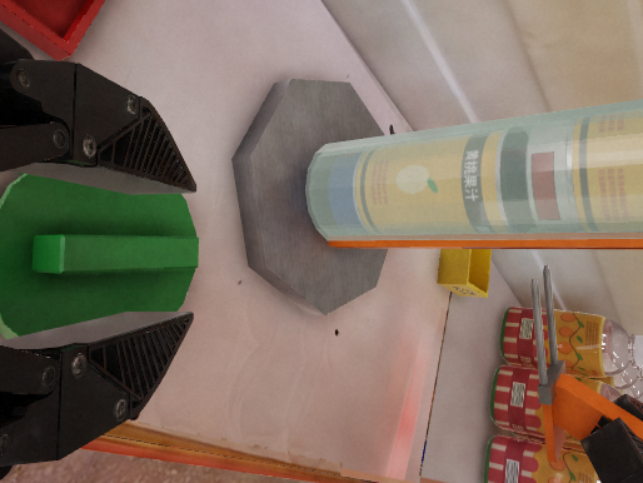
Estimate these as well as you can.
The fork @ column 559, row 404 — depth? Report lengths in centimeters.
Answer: The fork @ column 559, row 404 appears at a camera distance of 28.1 cm.
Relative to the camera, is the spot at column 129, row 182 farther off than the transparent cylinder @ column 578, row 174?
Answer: No
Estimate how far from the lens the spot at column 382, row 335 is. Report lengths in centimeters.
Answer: From the viewpoint of this photo, the spot at column 382, row 335 is 42.9 cm away.
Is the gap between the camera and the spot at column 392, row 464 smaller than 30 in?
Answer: Yes
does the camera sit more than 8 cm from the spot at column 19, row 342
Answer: Yes
